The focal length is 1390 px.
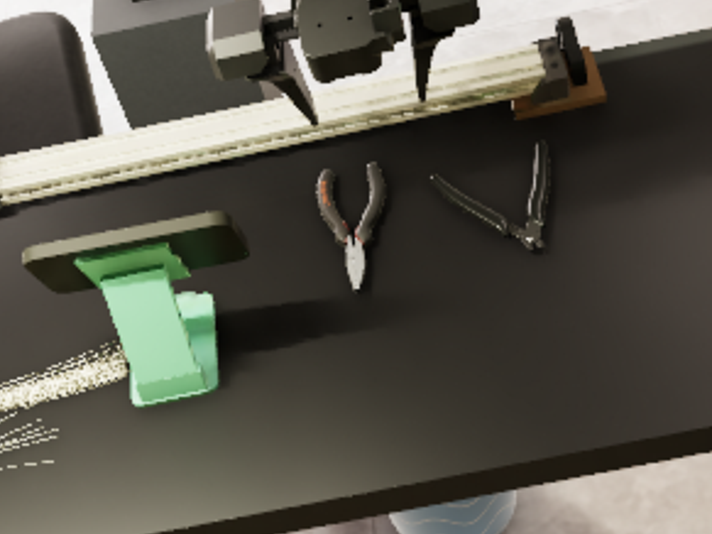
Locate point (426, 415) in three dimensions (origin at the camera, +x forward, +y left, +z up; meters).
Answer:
(0.973, -0.050, -0.103)

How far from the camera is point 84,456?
1.007 metres

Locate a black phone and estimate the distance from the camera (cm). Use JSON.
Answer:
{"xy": [204, 248], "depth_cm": 96.8}

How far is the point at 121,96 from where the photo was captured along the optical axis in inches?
54.58

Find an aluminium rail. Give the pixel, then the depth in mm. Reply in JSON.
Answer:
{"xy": [451, 89], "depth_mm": 1138}

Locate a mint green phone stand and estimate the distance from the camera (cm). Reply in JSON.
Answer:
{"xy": [170, 363], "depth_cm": 100.4}

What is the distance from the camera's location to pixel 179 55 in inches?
53.34

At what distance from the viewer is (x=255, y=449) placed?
3.223ft

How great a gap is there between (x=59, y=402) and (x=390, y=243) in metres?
0.276

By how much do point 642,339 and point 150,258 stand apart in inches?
13.72

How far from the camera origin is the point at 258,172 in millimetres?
1163

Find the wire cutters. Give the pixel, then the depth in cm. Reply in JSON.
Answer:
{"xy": [534, 216], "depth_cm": 106.2}

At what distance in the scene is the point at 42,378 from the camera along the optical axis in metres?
1.062

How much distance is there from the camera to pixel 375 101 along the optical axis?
1.152 meters

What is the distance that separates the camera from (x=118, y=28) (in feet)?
4.360

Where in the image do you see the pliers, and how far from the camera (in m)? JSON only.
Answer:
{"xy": [375, 182], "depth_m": 1.114}

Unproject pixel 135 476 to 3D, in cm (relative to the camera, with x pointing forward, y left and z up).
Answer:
(98.7, 15.5, -14.7)
